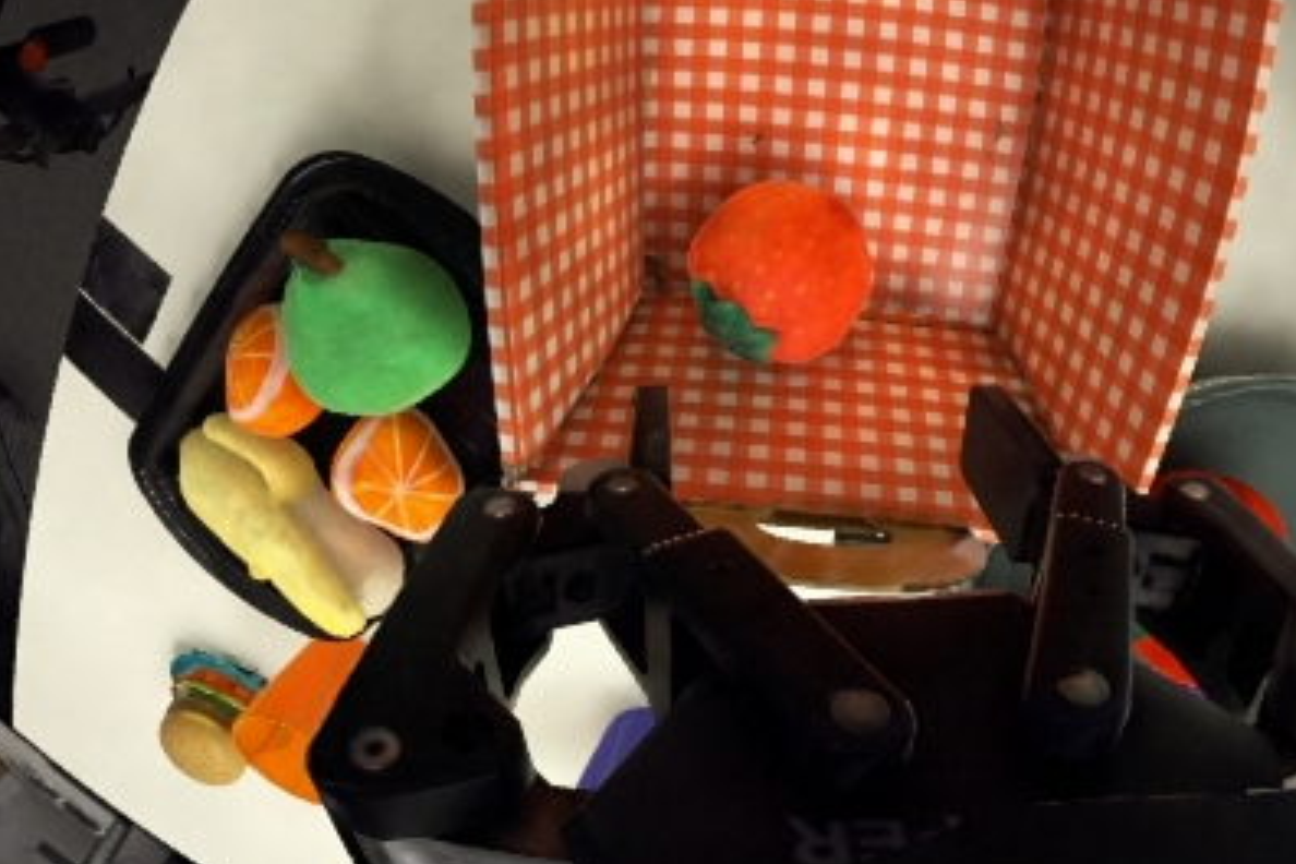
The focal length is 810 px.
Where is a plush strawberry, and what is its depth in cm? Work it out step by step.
Location: (760, 270)
Endpoints: (770, 180), (789, 362)
Size in pixels = √((789 - 770)² + (362 - 180)²) = 183 px
True size ≈ 5.5 cm
Depth = focal length × true size / size in pixels = 810 × 5.5 / 183 = 24.3 cm
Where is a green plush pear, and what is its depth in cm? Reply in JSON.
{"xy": [355, 319], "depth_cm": 22.6}
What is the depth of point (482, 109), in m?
0.169
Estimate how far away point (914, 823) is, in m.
0.070
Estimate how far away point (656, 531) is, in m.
0.111
